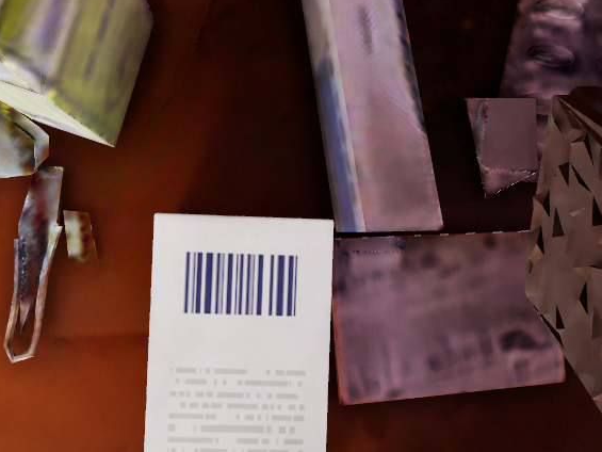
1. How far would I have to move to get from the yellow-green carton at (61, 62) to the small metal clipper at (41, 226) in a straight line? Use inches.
distance from the yellow-green carton at (61, 62) to the small metal clipper at (41, 226) is roughly 3.9 inches
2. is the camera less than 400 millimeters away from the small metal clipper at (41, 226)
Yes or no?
yes
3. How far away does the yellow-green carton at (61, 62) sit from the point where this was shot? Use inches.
The estimated depth of the yellow-green carton at (61, 62) from the camera is 6.4 inches.
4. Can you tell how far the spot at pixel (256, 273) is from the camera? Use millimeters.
The spot at pixel (256, 273) has a depth from the camera of 199 millimeters.
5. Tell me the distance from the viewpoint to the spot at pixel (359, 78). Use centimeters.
The camera sees the spot at pixel (359, 78) at a depth of 20.0 centimeters.
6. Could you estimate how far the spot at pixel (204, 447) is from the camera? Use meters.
The camera is separated from the spot at pixel (204, 447) by 0.198 meters.
